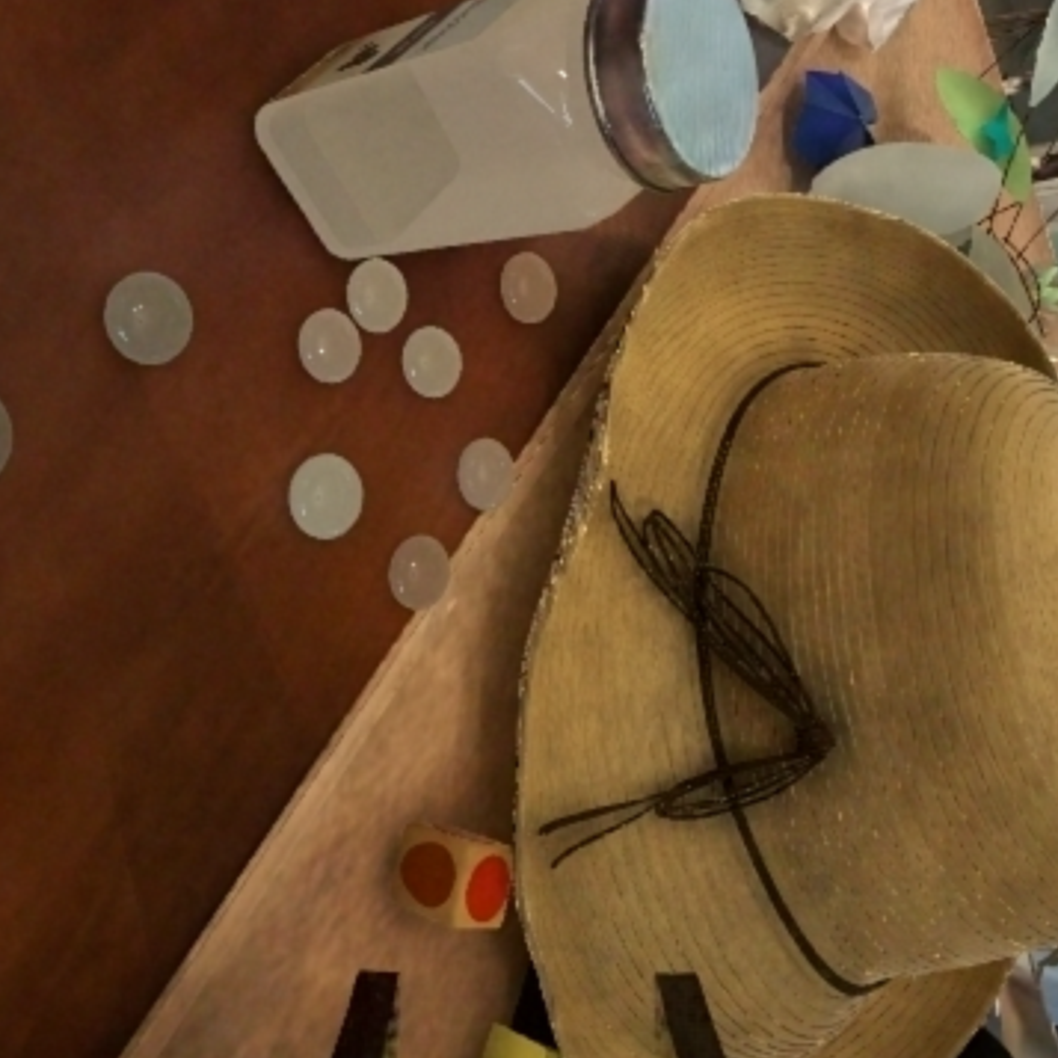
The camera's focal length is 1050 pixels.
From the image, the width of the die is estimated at 2.9cm.
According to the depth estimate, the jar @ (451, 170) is 21.6cm from the camera.
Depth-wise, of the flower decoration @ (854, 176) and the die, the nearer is the die.
